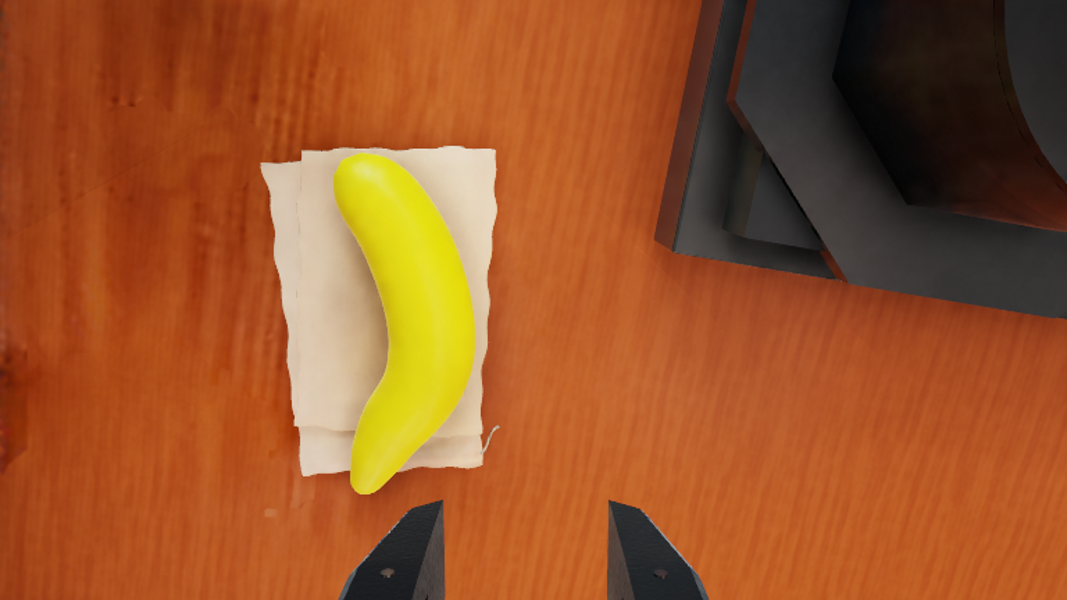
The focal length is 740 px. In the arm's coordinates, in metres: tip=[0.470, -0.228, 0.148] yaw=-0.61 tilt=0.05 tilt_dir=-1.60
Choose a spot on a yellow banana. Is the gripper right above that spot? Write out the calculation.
Yellow banana: pixel (407, 388)
Going straight down, the gripper lands at: (520, 403)
Offset right in the image ≈ -0.038 m
Offset up in the image ≈ 0.017 m
Image right, in the arm's axes = (cos(yaw), sin(yaw)) = (cos(-0.61), sin(-0.61)) = (0.820, -0.573)
Image up, in the arm's axes = (-sin(yaw), cos(yaw)) = (0.573, 0.820)
Move = offset right × image right + offset up × image up = -0.038 × (0.820, -0.573) + 0.017 × (0.573, 0.820) = (-0.021, 0.036) m
Goal = tip + move = (0.470, -0.228) + (-0.021, 0.036) = (0.449, -0.192) m
Length of the move = √((-0.021)² + 0.036²) = 0.042 m
Lined up (within 0.02 m)? 0.042 ≥ 0.02, so no
